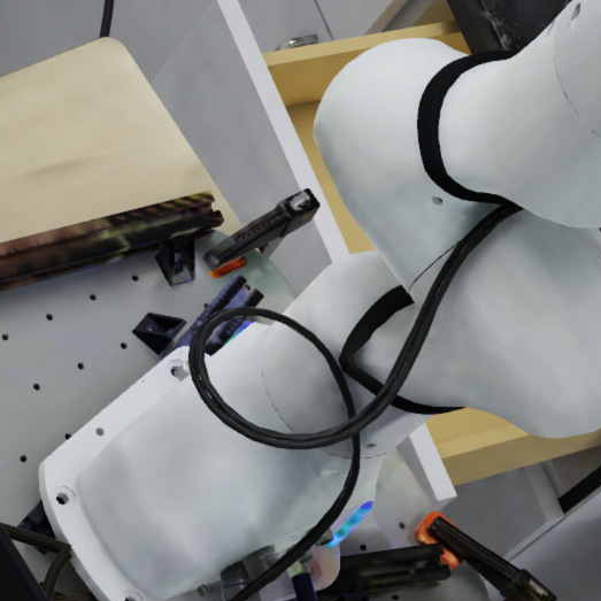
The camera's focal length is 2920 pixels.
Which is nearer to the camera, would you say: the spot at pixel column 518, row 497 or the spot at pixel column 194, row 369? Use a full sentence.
From the camera's viewpoint, the closer of the spot at pixel column 518, row 497 and the spot at pixel column 194, row 369 is the spot at pixel column 194, row 369.
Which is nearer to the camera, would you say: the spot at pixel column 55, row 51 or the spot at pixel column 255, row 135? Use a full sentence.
From the camera's viewpoint, the closer of the spot at pixel column 55, row 51 and the spot at pixel column 255, row 135 is the spot at pixel column 255, row 135.
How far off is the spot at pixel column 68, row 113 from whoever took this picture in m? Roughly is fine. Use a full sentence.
From where the picture was taken, the spot at pixel column 68, row 113 is about 2.1 m away.
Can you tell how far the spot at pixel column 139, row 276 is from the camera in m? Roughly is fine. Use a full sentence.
In camera coordinates, the spot at pixel column 139, row 276 has a depth of 2.0 m.
